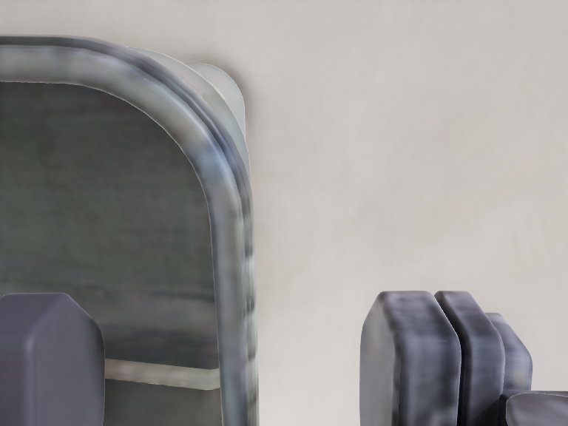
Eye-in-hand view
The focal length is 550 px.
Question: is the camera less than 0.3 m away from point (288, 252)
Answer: Yes

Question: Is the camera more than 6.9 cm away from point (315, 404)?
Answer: Yes

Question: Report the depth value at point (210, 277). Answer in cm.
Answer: 15.4 cm

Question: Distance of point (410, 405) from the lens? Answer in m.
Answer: 0.072 m

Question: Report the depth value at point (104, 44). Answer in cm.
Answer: 7.0 cm

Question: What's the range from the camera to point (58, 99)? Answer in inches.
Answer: 5.4 in

